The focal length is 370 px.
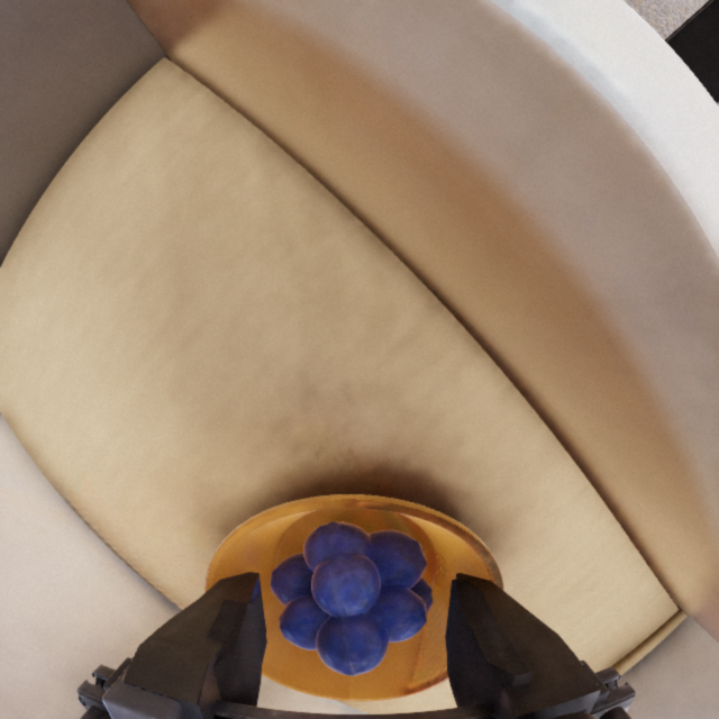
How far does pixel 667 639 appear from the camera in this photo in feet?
0.307

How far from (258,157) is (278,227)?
22 millimetres

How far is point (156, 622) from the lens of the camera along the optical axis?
0.314 ft

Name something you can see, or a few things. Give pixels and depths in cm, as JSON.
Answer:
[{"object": "blueberries", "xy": [379, 578], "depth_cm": 8.1}]

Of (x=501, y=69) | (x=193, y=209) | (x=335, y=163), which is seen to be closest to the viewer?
(x=501, y=69)

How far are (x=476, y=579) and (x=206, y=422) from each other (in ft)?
0.276

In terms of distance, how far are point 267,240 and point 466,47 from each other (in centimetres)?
8.1

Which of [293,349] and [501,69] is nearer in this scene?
[501,69]

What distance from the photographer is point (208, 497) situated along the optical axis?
102 millimetres

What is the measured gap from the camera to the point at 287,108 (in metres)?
0.062

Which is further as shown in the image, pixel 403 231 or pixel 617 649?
pixel 617 649

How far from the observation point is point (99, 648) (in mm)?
69

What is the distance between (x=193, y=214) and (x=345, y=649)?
11.9cm

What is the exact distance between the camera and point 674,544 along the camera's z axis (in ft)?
0.207

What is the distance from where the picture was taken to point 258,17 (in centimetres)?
3.5

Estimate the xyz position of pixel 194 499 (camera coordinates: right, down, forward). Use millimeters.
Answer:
(-52, 44, 102)

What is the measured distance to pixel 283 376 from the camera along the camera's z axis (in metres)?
0.098

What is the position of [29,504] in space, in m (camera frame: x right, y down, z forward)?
(-0.118, 0.052, 0.087)
